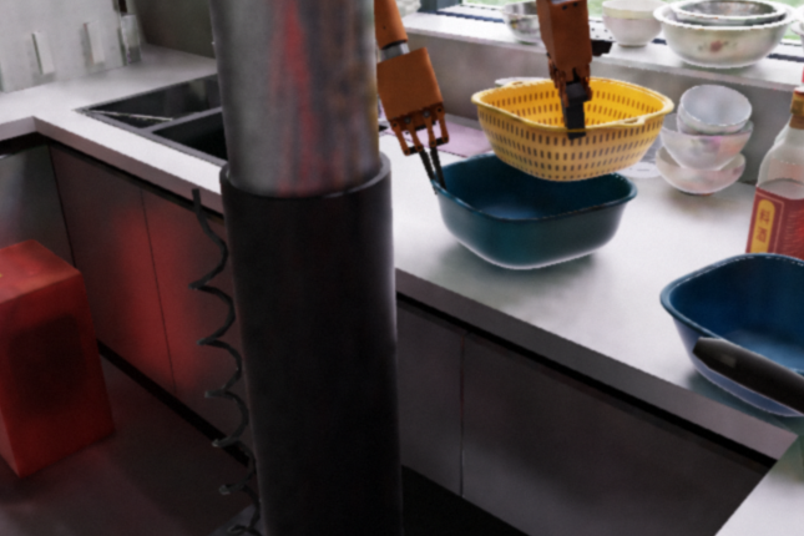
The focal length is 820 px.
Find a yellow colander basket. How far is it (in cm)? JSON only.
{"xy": [616, 116], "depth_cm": 118.2}
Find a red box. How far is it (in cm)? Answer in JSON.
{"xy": [26, 395], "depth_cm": 178.5}
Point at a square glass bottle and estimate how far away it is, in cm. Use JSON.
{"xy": [794, 191], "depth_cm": 100.2}
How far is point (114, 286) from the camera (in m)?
2.006
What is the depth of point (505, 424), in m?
1.141
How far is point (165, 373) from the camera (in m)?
1.954
